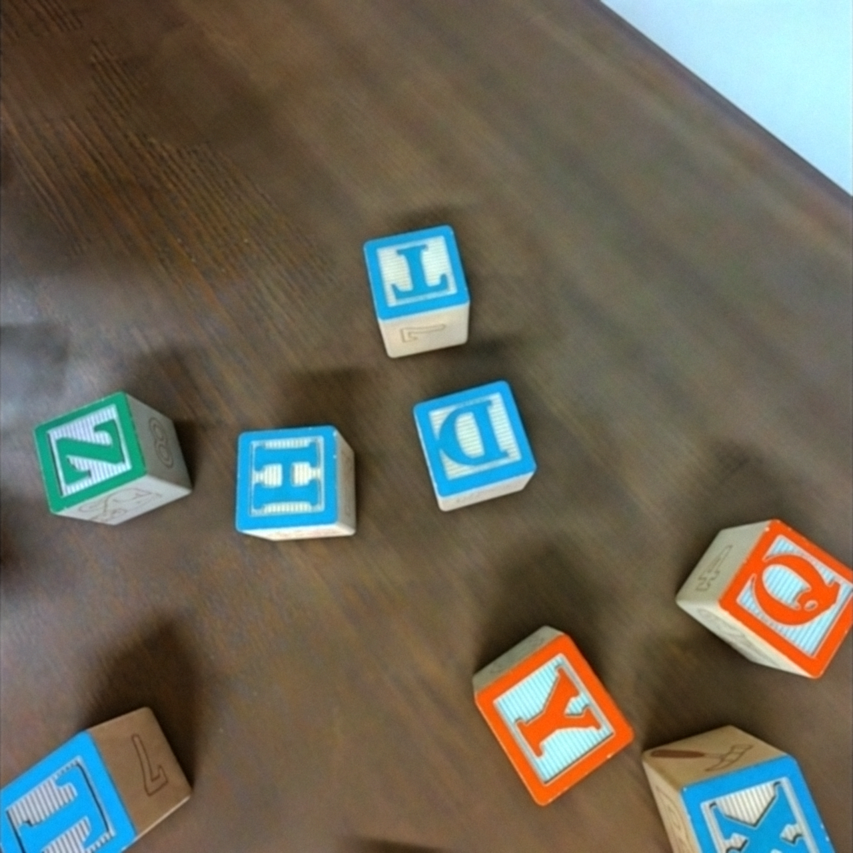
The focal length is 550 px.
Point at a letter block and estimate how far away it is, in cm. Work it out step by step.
Position in the image: (460, 462)
Edge pixels: (426, 459), (523, 431)
Span in pixels = √((523 − 426)² + (459 − 431)²) = 101 px
Real span ≈ 3.0 cm
Depth = focal length × real span ÷ span in pixels = 550 × 3.0 ÷ 101 = 16.3 cm
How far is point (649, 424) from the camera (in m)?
0.189
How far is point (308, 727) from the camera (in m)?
0.168
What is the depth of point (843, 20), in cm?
17.7
